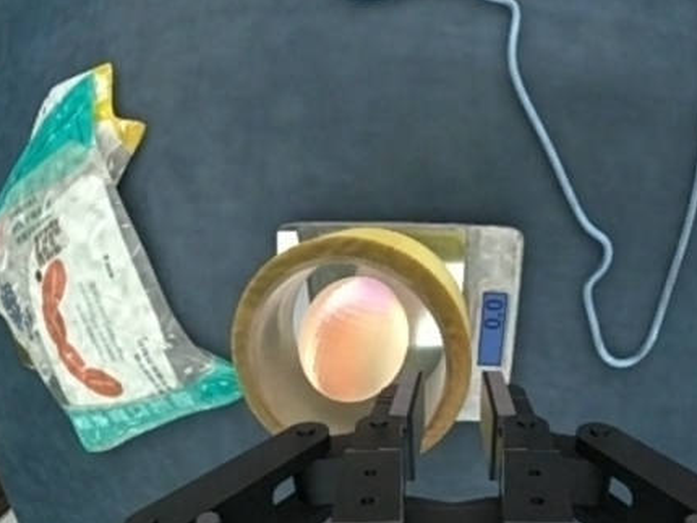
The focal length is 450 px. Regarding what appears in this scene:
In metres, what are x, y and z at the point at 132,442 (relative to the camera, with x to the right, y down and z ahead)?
(-0.174, 0.130, 0.304)

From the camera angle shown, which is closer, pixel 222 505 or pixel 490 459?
pixel 222 505

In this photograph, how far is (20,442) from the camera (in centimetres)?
34.8

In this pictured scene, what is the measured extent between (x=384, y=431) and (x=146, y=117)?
0.251m

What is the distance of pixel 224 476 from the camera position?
89 millimetres

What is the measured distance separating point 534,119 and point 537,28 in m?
0.054

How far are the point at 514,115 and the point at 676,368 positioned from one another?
17.5 cm

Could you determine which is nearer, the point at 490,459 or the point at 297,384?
the point at 490,459

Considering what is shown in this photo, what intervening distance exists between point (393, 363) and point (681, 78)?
22.1cm

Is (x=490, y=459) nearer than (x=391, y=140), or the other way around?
(x=490, y=459)

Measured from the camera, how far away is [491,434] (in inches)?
4.36

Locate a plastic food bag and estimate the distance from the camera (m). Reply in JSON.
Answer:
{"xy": [119, 153], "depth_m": 0.261}

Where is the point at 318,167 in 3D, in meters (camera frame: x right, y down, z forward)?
(-0.017, -0.051, 0.242)

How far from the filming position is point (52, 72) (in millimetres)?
279

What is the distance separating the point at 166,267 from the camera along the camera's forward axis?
10.72 inches

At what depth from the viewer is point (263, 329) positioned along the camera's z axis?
0.195 m

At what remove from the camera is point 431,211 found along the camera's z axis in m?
0.231

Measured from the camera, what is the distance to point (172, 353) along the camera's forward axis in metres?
0.255
